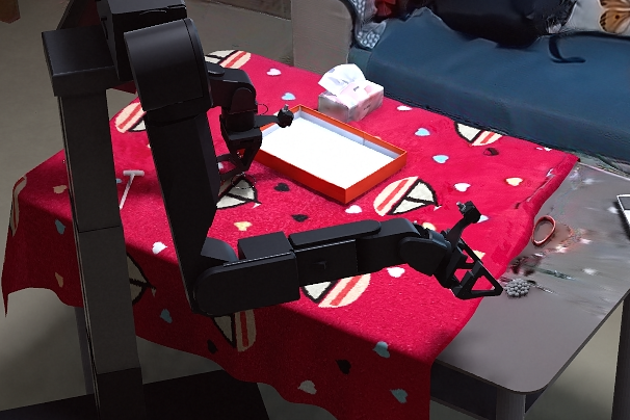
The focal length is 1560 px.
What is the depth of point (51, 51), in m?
2.48
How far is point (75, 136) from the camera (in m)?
2.50
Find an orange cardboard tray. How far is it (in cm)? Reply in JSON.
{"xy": [306, 153], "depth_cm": 321.4}
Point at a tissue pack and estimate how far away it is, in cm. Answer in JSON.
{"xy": [344, 83], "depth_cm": 331.9}
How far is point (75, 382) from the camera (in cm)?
367.0
